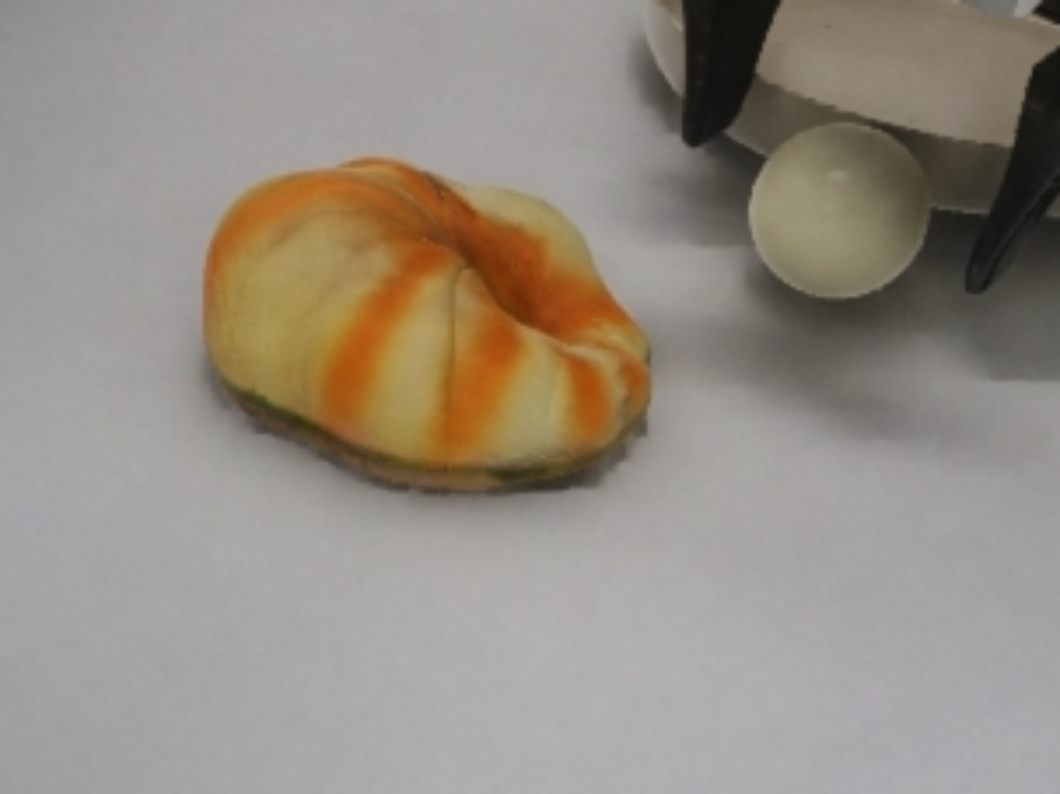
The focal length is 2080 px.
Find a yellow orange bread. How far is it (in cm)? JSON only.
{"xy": [341, 355], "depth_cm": 46.0}
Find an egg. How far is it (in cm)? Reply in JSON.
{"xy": [806, 215], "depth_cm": 53.8}
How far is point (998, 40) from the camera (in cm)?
74.1
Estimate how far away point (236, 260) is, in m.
0.476
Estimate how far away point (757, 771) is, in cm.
40.3
